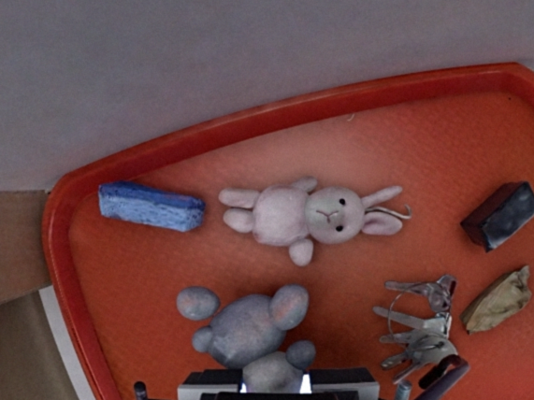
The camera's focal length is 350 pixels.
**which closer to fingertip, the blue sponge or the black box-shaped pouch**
the blue sponge

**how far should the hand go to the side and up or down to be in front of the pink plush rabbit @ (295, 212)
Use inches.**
right by 0.5 inches, then up by 3.4 inches

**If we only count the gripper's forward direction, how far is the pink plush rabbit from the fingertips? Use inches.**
1.5 inches

